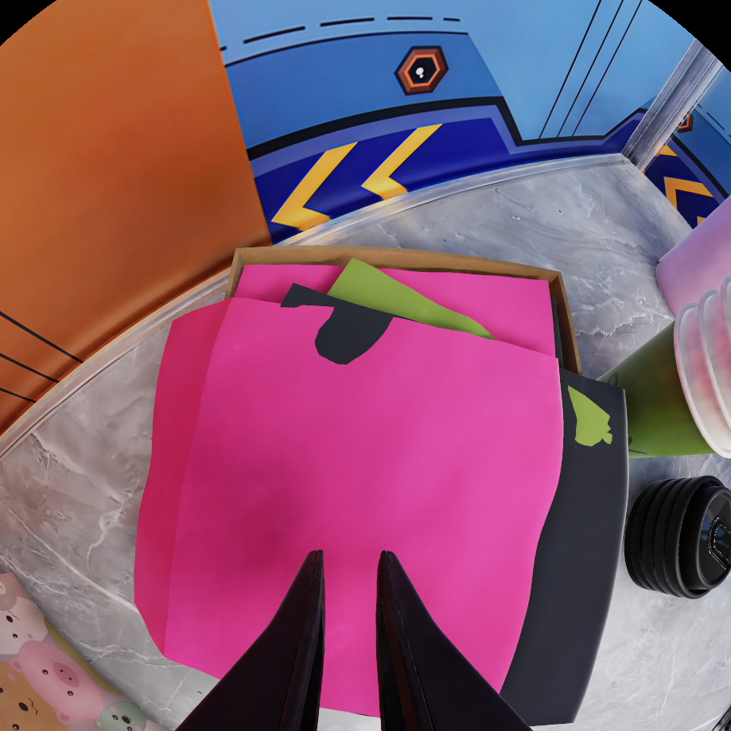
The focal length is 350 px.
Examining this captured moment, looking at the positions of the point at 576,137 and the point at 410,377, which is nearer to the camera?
the point at 410,377

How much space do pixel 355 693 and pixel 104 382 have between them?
0.263 meters

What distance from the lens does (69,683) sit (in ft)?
0.343

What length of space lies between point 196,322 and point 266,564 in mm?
122

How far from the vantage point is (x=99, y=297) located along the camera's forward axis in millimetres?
214

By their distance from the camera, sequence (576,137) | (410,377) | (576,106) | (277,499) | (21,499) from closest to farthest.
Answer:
1. (277,499)
2. (410,377)
3. (21,499)
4. (576,106)
5. (576,137)

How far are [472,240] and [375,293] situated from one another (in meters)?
0.149

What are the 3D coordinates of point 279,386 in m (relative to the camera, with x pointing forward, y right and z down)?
(0.147, -0.036, 0.009)

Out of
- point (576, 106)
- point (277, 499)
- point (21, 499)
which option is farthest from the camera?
point (576, 106)

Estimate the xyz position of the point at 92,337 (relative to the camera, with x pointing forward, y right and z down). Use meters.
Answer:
(0.239, -0.230, -0.033)

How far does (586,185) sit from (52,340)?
1.836 feet

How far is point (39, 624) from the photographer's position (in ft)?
0.429

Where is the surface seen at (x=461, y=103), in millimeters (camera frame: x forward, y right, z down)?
(240, 82, -227)

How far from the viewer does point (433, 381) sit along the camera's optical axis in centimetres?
15.2

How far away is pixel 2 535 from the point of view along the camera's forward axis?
6.45 inches

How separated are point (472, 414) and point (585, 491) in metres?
0.072

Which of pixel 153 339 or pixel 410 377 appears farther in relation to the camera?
pixel 153 339

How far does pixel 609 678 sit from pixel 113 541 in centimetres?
39.5

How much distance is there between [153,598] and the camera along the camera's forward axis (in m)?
0.119

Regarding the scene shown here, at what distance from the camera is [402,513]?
13.1cm

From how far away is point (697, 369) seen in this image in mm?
116

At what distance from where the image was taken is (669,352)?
0.452ft
